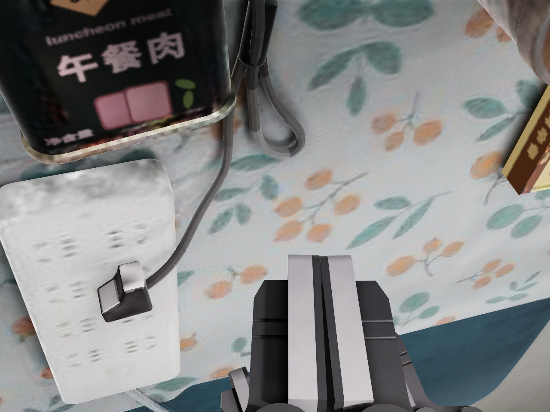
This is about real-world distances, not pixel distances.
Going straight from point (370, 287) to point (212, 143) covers 239 mm.
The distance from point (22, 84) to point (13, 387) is 337 mm.
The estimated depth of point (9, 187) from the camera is 328 mm.
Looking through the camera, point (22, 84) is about 230 mm away.
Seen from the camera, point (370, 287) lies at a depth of 134 mm.
